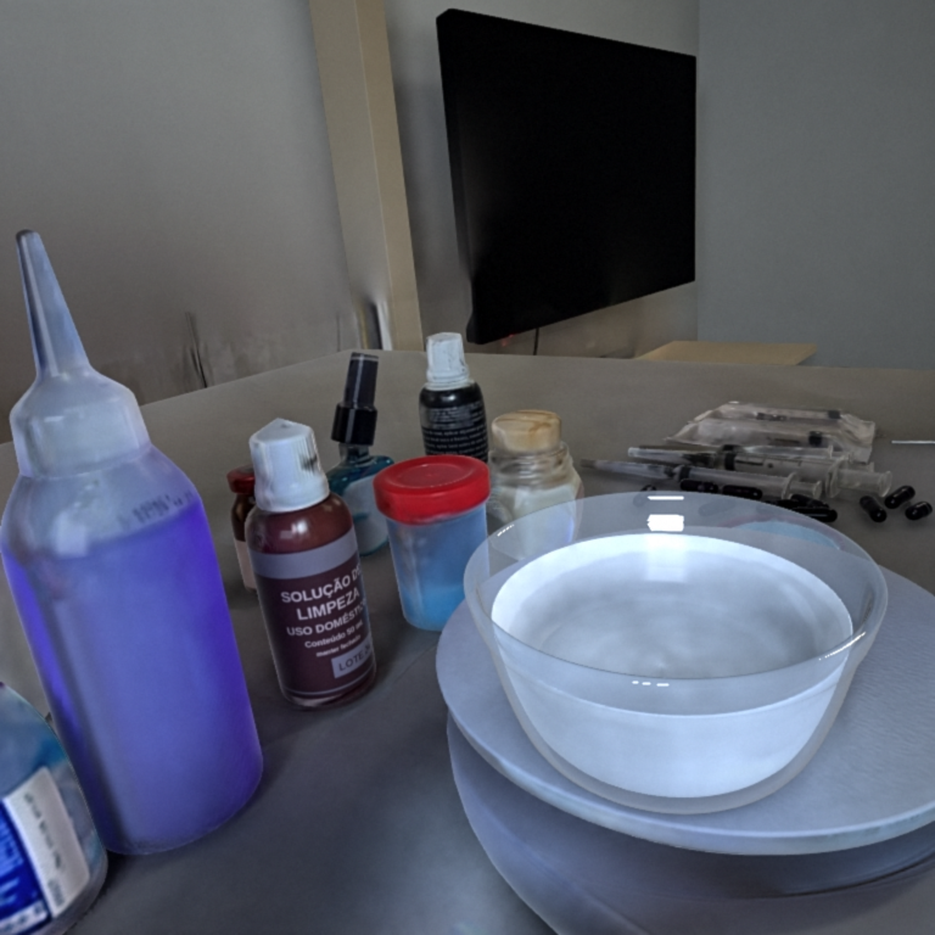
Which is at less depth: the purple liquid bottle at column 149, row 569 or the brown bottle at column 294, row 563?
purple liquid bottle

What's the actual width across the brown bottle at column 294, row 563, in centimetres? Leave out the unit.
3.3

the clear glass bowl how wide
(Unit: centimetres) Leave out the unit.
6.3

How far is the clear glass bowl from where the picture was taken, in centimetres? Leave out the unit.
17.0

